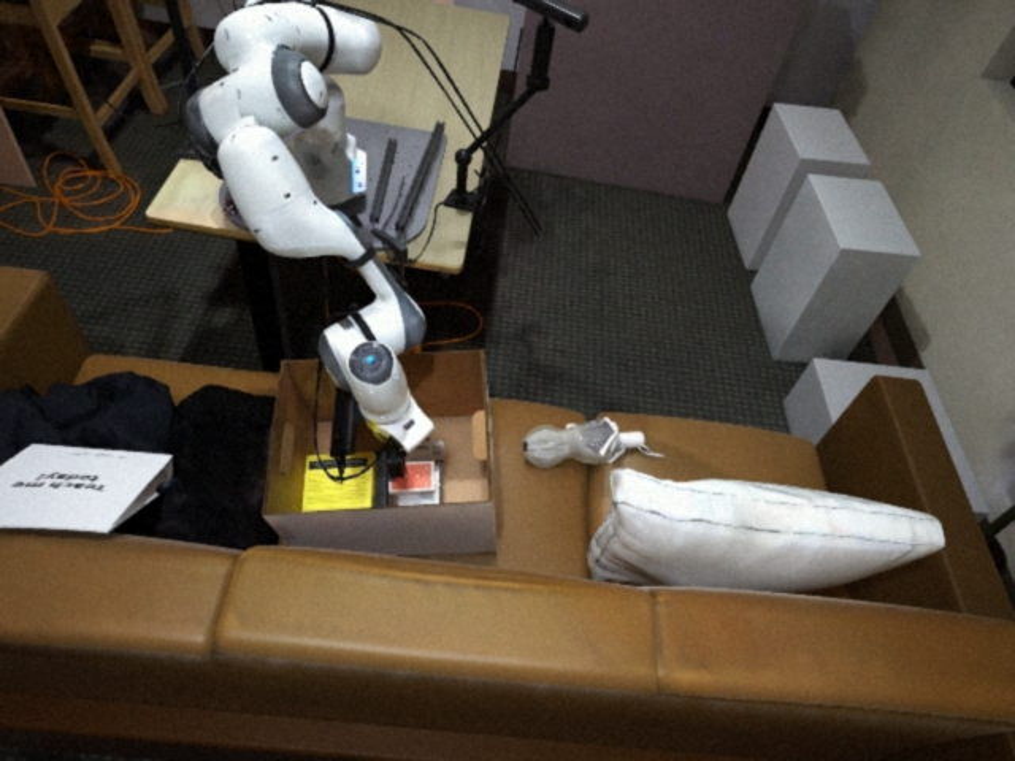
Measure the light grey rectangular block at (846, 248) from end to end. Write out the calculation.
Actual span ≈ 66.1 cm
Edge pixels: (788, 361), (881, 182)
Apparent span = √((881 - 788)² + (361 - 182)²) = 202 px
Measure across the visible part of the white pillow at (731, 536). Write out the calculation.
Actual span ≈ 53.5 cm
Edge pixels: (602, 524), (924, 556)
Apparent span = √((924 - 602)² + (556 - 524)²) = 324 px
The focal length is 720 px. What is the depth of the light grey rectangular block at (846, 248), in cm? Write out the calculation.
Depth = focal length · actual span / apparent span = 720 · 66.1 / 202 = 235.6 cm
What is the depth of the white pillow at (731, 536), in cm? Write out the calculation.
Depth = focal length · actual span / apparent span = 720 · 53.5 / 324 = 118.9 cm
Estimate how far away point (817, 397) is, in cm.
219.7
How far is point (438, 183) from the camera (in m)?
1.721
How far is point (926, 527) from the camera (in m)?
1.200
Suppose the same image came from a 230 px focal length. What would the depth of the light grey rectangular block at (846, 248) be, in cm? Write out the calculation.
Depth = focal length · actual span / apparent span = 230 · 66.1 / 202 = 75.3 cm
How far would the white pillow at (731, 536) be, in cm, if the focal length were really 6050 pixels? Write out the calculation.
Depth = focal length · actual span / apparent span = 6050 · 53.5 / 324 = 999.0 cm
